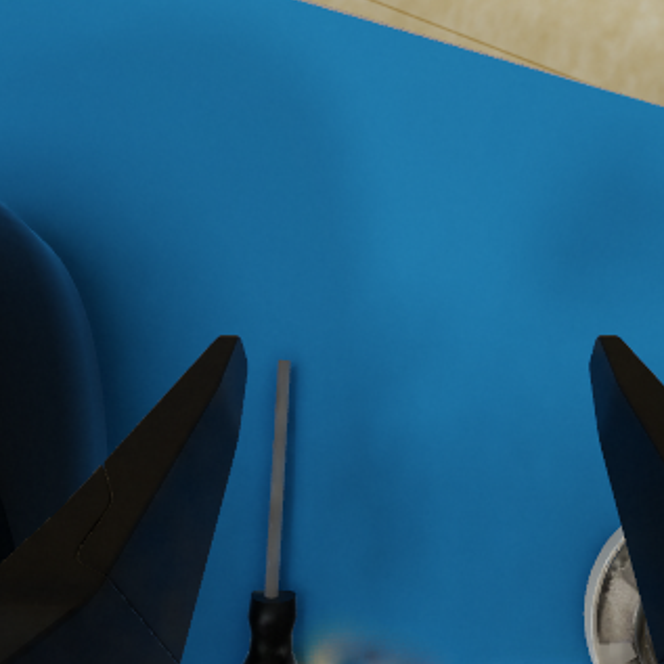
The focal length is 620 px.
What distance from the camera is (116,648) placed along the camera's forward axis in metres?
0.095

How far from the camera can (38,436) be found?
0.250 meters

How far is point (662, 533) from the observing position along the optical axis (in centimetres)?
9.6

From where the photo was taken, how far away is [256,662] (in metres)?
0.298

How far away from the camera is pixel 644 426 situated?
98 millimetres

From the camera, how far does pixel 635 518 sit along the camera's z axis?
0.106 meters

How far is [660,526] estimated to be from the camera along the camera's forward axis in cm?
9.6

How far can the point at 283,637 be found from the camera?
29.9 cm

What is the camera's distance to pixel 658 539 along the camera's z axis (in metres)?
0.098
